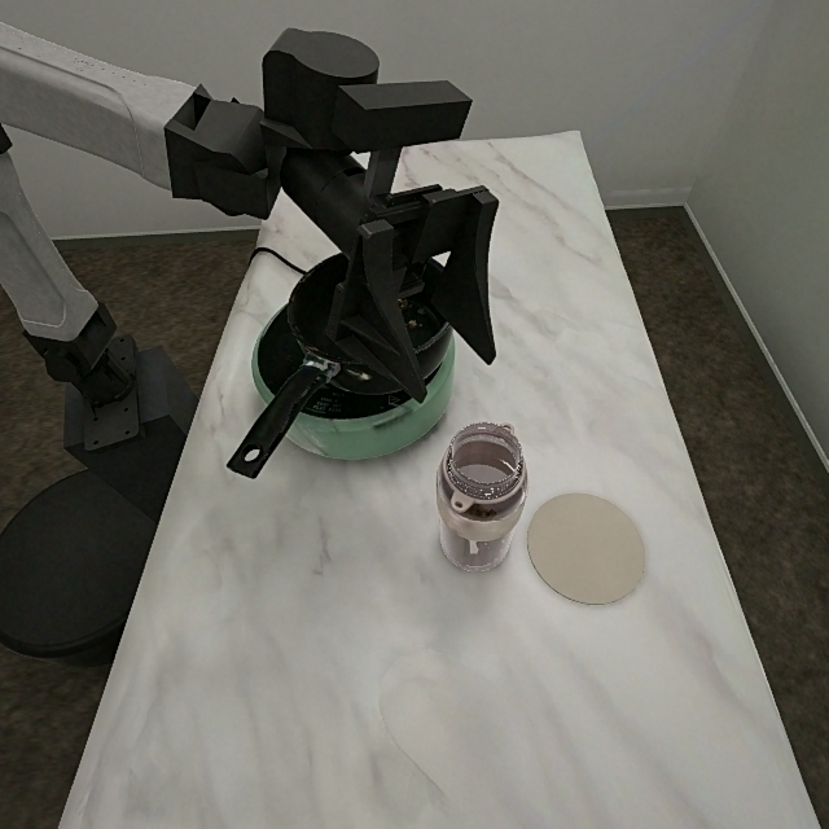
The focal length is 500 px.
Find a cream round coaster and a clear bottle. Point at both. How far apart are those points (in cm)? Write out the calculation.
Cream round coaster: pixel (558, 544), depth ≈ 55.5 cm
Clear bottle: pixel (473, 503), depth ≈ 40.6 cm
Offset in the image plane ≈ 13.3 cm
Depth offset = 55.5 - 40.6 = 14.9 cm
Total distance = sqrt(offset in the image plane^2 + depth offset^2) = sqrt(13.3^2 + 14.9^2) = 20.0 cm
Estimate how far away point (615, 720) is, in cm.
46.2
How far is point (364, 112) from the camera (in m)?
0.27
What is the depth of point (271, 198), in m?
0.39
